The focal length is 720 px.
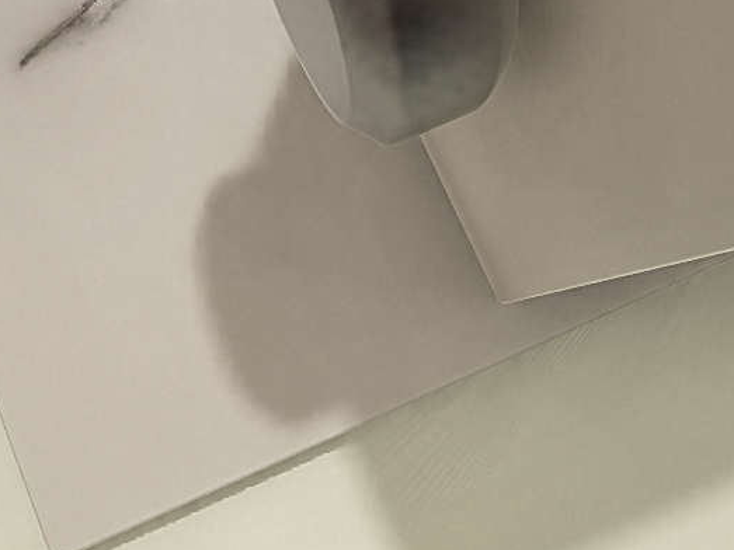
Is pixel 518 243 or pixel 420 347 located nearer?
pixel 518 243

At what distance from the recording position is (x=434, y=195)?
0.286 meters

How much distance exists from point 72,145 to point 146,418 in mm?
112

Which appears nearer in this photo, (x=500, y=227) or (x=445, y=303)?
(x=500, y=227)

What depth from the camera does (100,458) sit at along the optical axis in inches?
10.48

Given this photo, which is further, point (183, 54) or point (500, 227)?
point (183, 54)

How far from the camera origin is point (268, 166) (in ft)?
0.926

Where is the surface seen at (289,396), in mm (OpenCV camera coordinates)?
(-29, 46, 274)

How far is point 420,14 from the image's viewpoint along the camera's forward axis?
12.1 centimetres

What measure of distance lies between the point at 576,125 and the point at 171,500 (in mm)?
196

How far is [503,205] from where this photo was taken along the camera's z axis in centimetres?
23.0

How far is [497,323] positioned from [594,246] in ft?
0.345

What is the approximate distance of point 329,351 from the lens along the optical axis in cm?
27.7

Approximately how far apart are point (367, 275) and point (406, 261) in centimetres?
1.6

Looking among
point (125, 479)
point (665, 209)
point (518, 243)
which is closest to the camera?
point (665, 209)

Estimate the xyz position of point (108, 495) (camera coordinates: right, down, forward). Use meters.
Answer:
(-0.096, 0.082, 0.265)

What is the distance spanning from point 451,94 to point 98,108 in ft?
0.622

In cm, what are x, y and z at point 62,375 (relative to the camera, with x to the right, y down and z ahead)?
(-11.6, 3.8, 26.8)

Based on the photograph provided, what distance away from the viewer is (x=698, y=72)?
0.117 meters

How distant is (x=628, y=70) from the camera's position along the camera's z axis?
0.134 m

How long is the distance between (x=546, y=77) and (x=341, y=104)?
0.048 meters

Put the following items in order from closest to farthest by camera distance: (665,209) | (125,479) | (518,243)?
(665,209) → (518,243) → (125,479)

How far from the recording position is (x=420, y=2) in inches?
4.70
